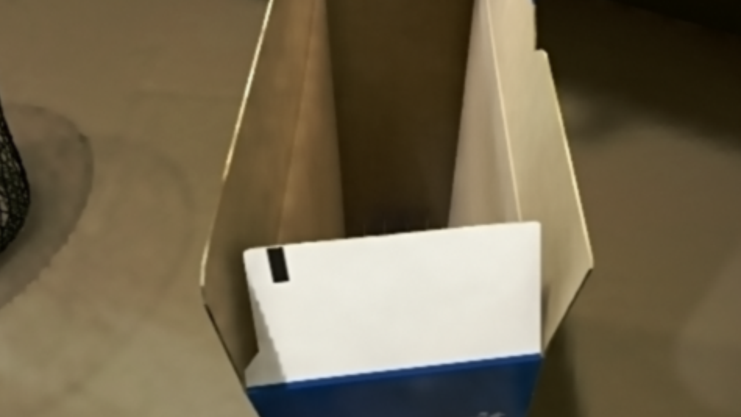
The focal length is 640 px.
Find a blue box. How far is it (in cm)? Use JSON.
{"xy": [398, 392], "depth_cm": 12.5}
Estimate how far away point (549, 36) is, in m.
0.554
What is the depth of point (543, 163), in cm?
12.7
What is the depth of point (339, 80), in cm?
26.1
